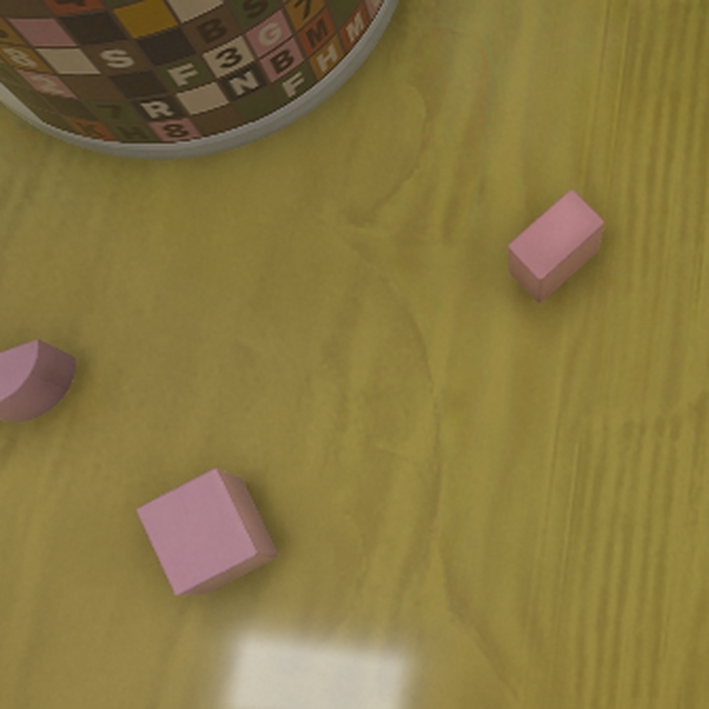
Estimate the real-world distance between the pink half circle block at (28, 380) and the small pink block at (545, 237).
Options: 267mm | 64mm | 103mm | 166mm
166mm
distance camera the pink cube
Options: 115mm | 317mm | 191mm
317mm
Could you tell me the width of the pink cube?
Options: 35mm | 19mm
35mm
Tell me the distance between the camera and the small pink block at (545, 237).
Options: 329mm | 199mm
329mm
